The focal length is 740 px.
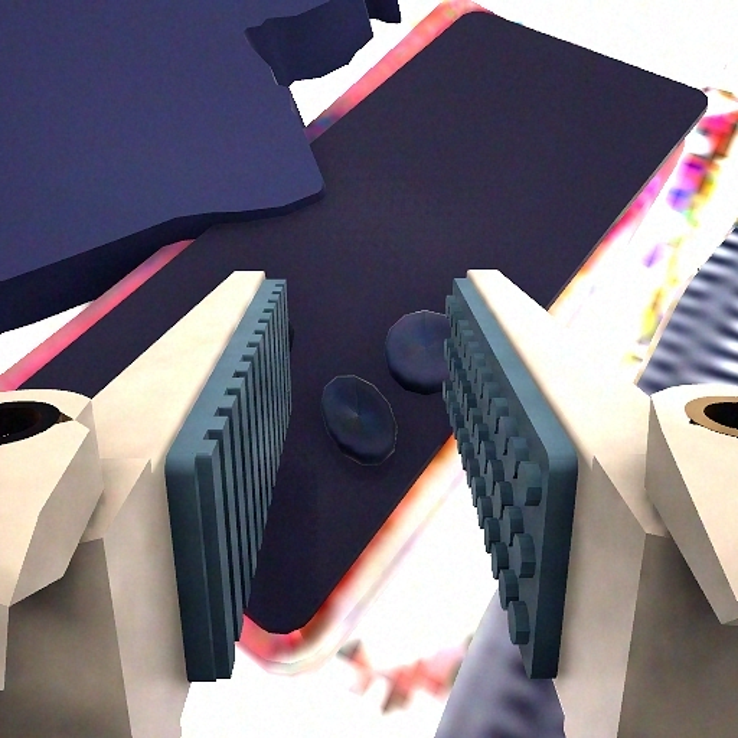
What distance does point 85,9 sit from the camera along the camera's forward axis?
0.542ft

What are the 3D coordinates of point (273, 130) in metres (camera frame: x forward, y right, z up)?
(0.157, -0.020, 0.051)

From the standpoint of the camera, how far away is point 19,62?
0.155m

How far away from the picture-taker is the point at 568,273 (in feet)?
0.459

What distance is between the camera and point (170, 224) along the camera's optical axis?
0.471 ft

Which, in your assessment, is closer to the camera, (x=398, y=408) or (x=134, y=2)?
(x=398, y=408)

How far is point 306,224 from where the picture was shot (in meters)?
0.146

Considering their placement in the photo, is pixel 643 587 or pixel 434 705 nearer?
pixel 643 587

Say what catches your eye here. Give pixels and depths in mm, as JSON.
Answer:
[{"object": "black button", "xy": [348, 401], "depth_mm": 120}]

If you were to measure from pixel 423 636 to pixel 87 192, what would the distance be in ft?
0.337

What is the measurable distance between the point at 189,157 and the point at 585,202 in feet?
0.268

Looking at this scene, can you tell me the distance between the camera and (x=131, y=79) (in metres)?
0.159

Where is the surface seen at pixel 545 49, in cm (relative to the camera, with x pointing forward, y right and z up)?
(17.7, 4.2, 7.6)

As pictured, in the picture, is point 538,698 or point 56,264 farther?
point 56,264

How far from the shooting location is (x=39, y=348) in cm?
13.4

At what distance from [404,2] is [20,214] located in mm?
124

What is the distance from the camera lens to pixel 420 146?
0.159m

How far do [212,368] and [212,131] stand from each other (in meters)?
0.106
